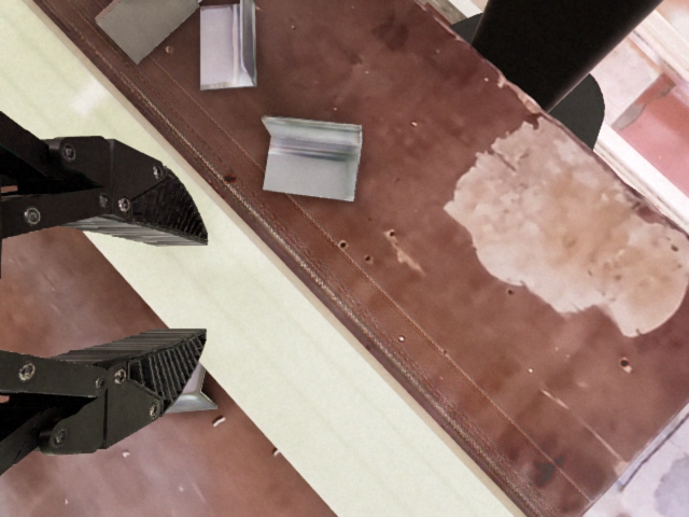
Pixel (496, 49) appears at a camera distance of twenty inches.
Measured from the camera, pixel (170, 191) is six inches away.
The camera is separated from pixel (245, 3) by nine inches.
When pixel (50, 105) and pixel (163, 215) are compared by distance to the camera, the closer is pixel (163, 215).
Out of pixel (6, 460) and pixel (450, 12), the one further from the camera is pixel (450, 12).
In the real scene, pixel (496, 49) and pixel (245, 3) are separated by fifteen inches, point to point.
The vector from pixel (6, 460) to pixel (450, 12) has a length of forty-nine inches.
